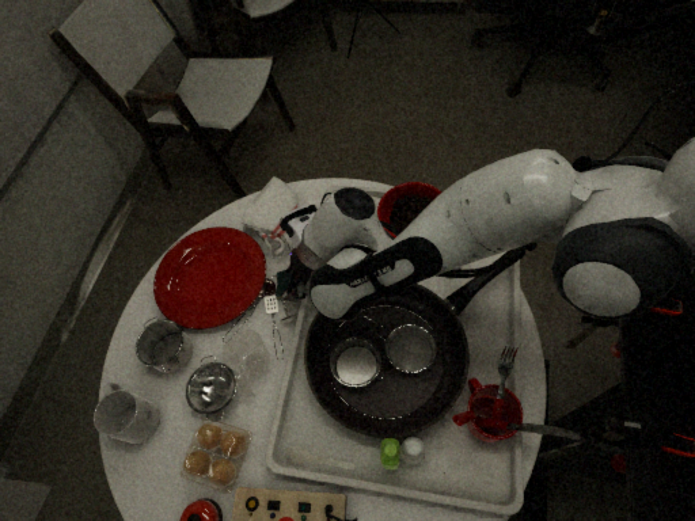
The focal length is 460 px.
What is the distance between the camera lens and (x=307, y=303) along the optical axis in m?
0.97

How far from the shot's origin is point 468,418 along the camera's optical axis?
0.73 meters

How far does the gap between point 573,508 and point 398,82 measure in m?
1.99

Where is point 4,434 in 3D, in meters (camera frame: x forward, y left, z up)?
(1.606, 1.204, -0.613)

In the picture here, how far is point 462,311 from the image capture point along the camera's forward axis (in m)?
0.91

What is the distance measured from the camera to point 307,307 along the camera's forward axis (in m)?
0.97

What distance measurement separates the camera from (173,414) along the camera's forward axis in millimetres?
908

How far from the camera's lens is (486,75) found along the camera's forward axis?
7.657 feet

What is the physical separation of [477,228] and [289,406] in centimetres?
54.1

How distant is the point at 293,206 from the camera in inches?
43.34

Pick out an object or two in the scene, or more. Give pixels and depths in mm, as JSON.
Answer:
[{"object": "black office chair", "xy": [597, 84], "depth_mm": 2174}, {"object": "clear food package", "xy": [224, 457], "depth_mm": 792}, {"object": "whitish cup", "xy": [124, 417], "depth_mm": 907}, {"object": "round silver container", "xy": [220, 377], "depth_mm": 923}, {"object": "armchair", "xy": [137, 40], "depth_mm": 1800}, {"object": "red plate", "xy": [221, 277], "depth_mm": 1045}]

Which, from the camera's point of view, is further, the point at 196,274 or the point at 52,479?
the point at 52,479

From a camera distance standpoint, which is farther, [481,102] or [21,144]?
[481,102]

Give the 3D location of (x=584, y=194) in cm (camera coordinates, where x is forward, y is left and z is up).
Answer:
(49.1, -25.4, 7.1)

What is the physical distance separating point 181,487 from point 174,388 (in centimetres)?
18.8

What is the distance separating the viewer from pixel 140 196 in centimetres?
215.8

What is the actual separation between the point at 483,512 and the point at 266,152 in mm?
1835

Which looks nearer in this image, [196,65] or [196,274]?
[196,274]
